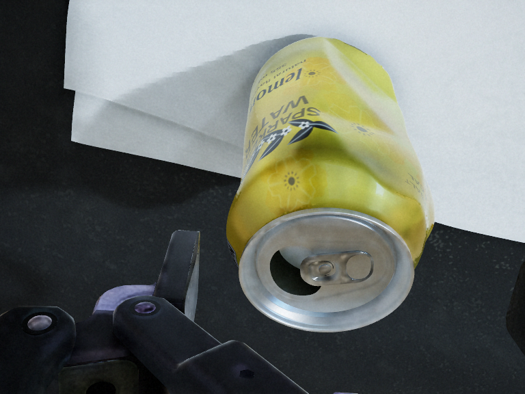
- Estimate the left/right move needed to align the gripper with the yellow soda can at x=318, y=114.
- left by 0.008 m
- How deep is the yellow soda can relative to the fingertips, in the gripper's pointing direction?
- 0.035 m
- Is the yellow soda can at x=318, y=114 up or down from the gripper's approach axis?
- up
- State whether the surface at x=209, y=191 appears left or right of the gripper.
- left
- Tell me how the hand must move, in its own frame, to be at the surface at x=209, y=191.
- left by 0.054 m, down by 0.033 m and forward by 0.137 m
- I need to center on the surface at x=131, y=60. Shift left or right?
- left
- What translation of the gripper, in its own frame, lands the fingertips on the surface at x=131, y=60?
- left by 0.085 m, up by 0.039 m and forward by 0.116 m
